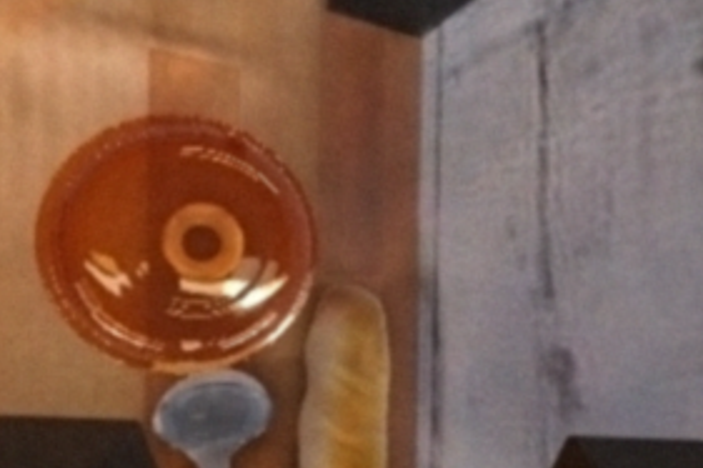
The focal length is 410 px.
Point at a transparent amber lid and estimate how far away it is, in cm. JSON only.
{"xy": [126, 261], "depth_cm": 12.0}
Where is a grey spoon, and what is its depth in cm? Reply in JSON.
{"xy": [226, 401], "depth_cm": 14.4}
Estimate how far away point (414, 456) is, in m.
0.185
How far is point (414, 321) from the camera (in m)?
0.184
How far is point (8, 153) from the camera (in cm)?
11.9
